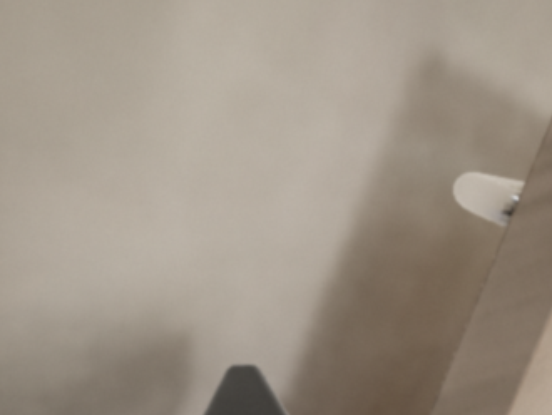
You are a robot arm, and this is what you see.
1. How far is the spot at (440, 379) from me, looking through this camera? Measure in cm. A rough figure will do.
27 cm.
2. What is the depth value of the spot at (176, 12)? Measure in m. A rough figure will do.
0.09 m.
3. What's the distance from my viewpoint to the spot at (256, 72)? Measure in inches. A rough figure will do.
4 in.
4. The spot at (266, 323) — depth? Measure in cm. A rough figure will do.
15 cm.
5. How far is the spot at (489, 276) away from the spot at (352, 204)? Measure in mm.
36 mm.
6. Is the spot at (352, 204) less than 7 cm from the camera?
No.
